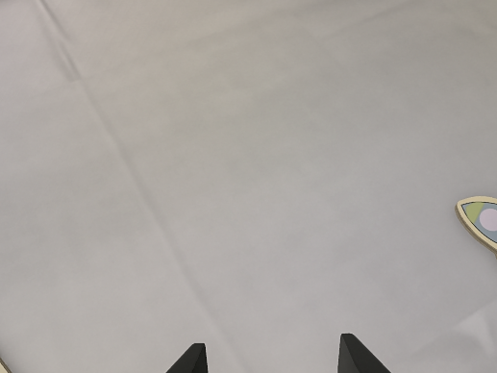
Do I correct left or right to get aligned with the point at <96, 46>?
That's left.

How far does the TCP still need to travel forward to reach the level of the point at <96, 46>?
225 mm along the approach axis.

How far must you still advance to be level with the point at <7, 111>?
Still 173 mm.

